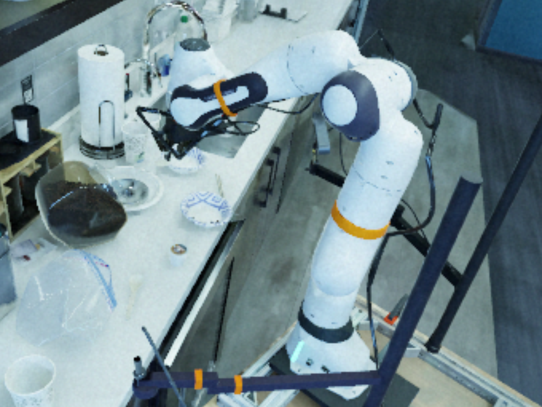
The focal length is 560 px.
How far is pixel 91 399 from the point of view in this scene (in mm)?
1112

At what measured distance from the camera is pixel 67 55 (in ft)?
5.612

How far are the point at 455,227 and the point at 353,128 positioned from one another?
30.3 centimetres

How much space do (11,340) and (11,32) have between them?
65.9cm

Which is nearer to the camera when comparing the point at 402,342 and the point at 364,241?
the point at 402,342

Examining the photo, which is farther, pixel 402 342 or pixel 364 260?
pixel 364 260

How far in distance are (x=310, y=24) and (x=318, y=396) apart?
2.430 meters

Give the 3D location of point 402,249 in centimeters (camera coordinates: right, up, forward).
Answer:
(71.5, -25.2, 306.7)

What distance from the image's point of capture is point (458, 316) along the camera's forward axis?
2.713 meters

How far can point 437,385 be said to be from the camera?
1.401m

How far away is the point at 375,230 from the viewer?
1071mm

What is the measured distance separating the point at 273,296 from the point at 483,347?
38.80 inches

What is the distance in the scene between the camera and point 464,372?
4.595 ft

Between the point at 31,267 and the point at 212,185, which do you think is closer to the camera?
the point at 31,267

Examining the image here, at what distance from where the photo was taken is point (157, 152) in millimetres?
1885

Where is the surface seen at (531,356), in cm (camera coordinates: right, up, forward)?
(118.6, -69.7, 257.9)

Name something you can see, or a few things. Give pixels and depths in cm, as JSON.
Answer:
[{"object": "transparent container", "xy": [74, 219], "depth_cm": 137.6}, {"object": "plastic zip bag", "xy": [80, 296], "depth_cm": 122.1}, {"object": "black container", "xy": [32, 136], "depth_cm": 145.0}]

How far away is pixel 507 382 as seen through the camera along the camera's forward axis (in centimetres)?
243.6
